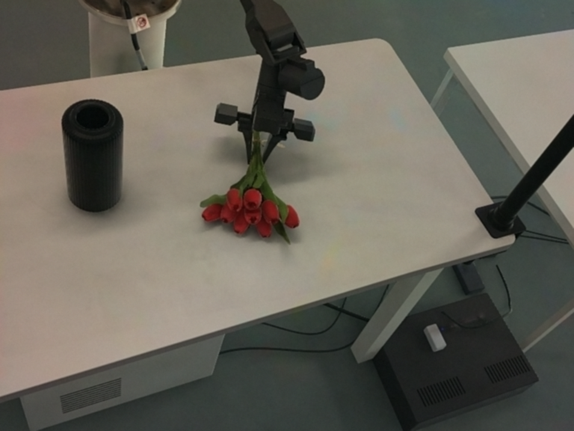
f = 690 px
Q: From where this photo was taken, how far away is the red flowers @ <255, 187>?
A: In camera coordinates, the red flowers @ <255, 187> has a depth of 3.9ft.
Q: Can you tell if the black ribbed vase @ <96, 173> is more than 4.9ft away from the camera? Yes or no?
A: no
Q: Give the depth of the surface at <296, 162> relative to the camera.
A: The range from the camera to the surface at <296, 162> is 4.5ft.
